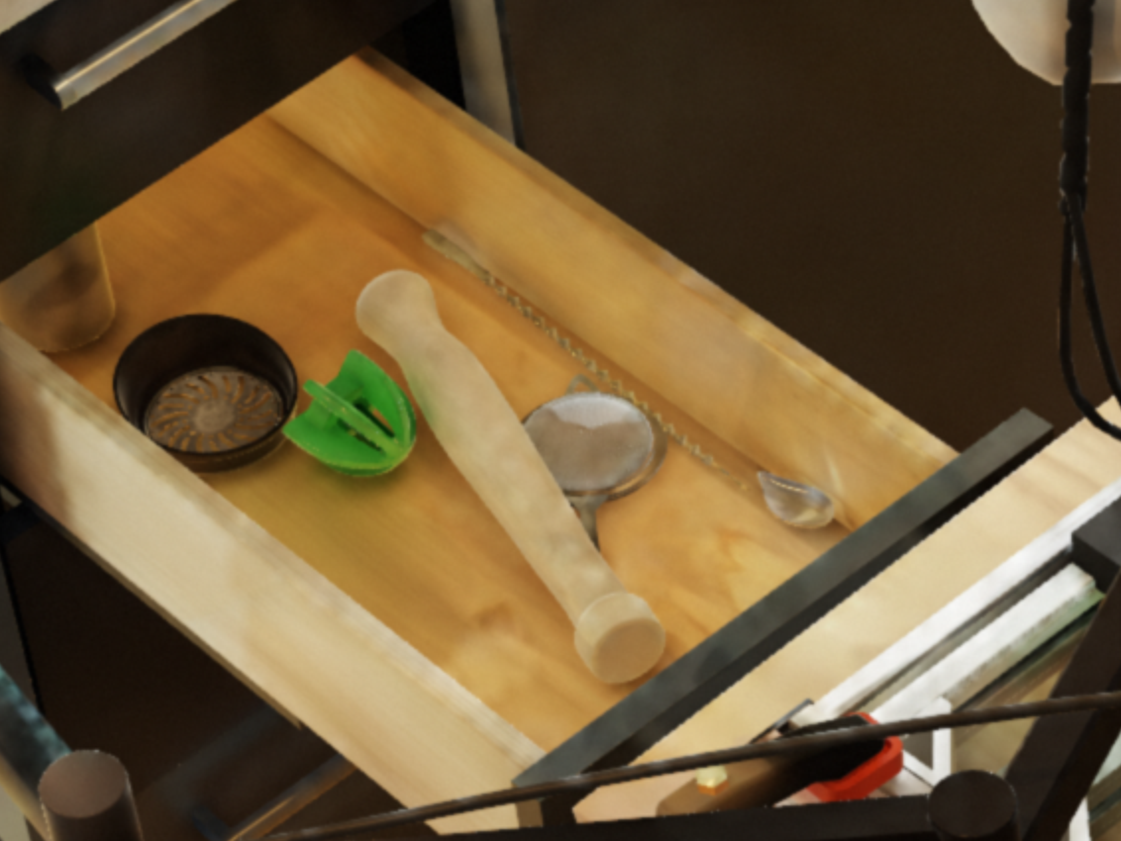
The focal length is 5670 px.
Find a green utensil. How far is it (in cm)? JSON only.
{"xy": [373, 388], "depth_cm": 275.2}
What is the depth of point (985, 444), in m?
2.57
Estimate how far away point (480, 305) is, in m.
2.85
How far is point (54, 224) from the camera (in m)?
2.74
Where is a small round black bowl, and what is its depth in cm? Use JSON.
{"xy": [230, 341], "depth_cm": 282.9}
